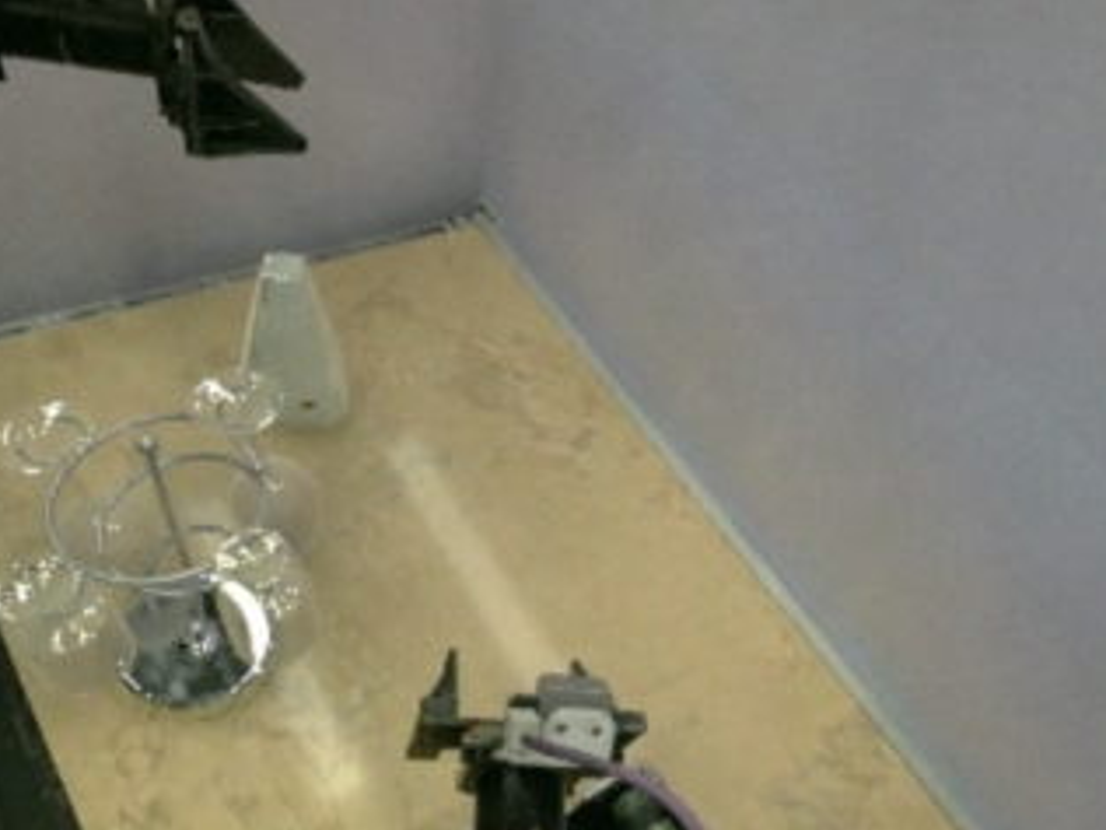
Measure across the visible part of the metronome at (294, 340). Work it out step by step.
Actual size ~ 7.6 cm
Opposite edges: (266, 344), (335, 335)
Apparent size = sqrt((335 - 266)**2 + (344 - 335)**2) = 70 px
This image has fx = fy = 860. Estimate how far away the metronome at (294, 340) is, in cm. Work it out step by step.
Depth = focal length * actual size / apparent size = 860 * 7.6 / 70 = 93.4 cm
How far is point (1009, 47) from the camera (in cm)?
61.2
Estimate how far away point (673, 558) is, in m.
1.019
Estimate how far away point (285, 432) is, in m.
0.984
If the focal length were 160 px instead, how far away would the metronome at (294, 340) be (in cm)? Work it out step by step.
Depth = focal length * actual size / apparent size = 160 * 7.6 / 70 = 17.4 cm
